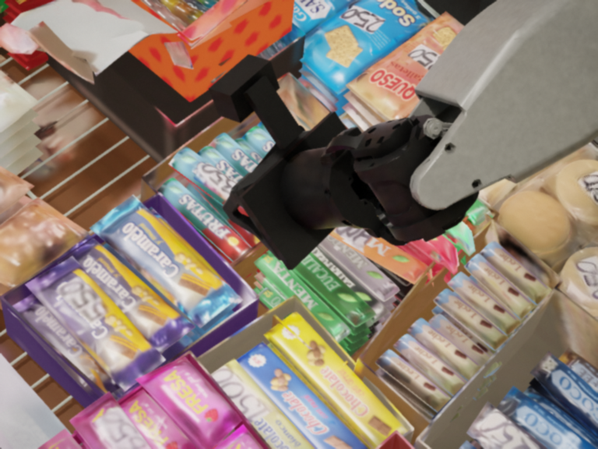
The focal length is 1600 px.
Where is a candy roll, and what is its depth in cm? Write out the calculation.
Position in the image: (189, 167)
Edges: (194, 185), (210, 164)
Span in the image = sqrt((210 - 194)**2 + (185 - 164)**2) = 26 px
Real span ~ 2.1 cm
Distance = focal length * real span / span in the image = 1600 * 2.1 / 26 = 129.2 cm
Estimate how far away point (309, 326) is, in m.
1.214
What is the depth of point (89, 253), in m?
1.210
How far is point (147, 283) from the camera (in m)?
1.222
